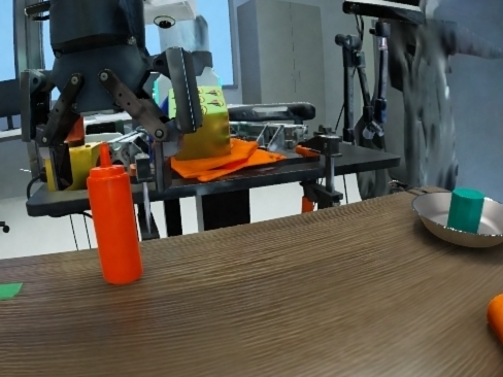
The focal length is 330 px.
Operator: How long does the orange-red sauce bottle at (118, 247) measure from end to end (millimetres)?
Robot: 113
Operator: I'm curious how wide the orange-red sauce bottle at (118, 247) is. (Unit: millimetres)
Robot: 33
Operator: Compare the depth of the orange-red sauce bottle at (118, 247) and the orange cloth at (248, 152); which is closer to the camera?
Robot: orange-red sauce bottle
